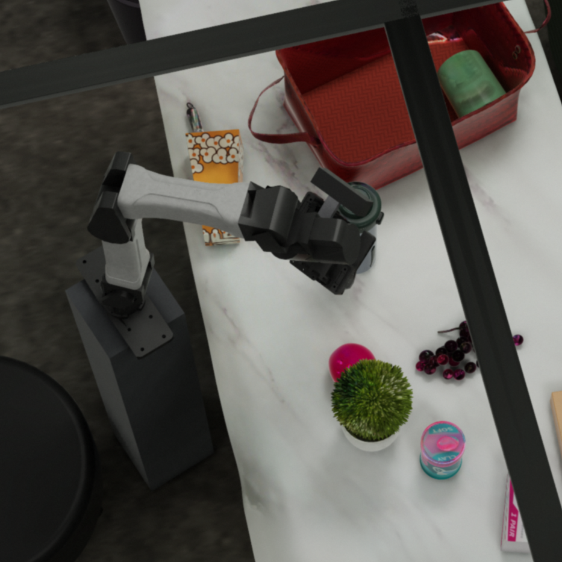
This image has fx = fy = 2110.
Input: Compute the depth of the potted green plant at (382, 414) in camera coordinates. [centimetres]
Output: 306 centimetres
Input: depth from camera for the pink teal tub at (447, 461)
[centimetres]
Output: 316 centimetres
Input: What's the camera depth reading for the point at (427, 160)? [centimetres]
Output: 120 centimetres
Input: How far off is the point at (164, 206) from whoever took this picture? [centimetres]
Output: 292 centimetres
Input: Find the real distance, not the image one, between the point at (164, 206) and the pink teal tub at (447, 461). [centimetres]
Output: 61 centimetres
Input: Camera-to-point at (356, 294) range? [centimetres]
Output: 336 centimetres
